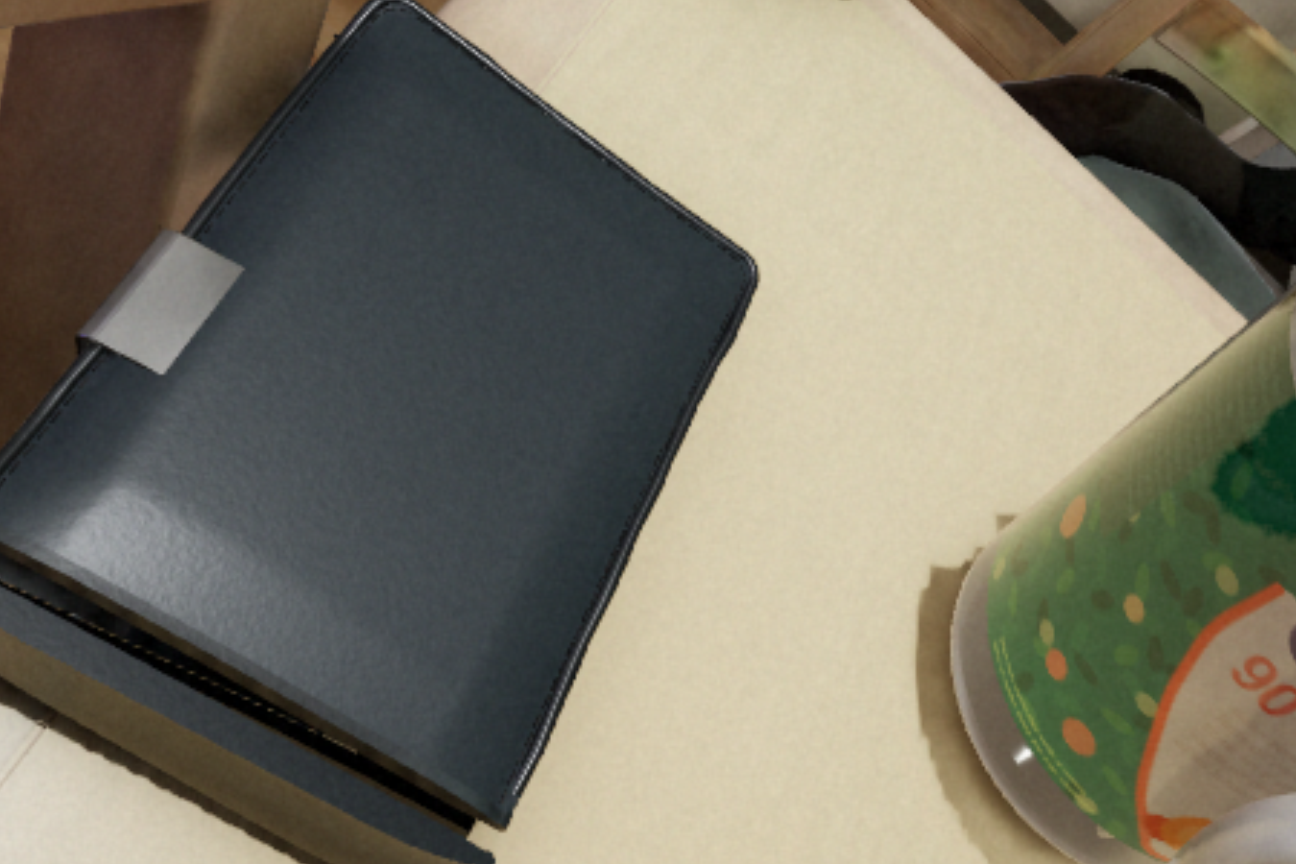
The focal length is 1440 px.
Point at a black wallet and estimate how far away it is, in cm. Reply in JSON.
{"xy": [390, 563], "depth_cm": 19.8}
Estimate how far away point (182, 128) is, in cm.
21.1
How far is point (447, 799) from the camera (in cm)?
19.4
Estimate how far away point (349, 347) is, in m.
0.206
